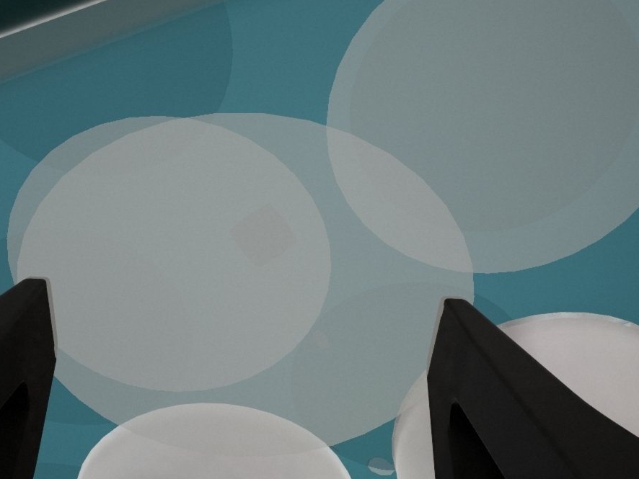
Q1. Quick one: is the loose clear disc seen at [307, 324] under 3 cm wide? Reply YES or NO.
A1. NO

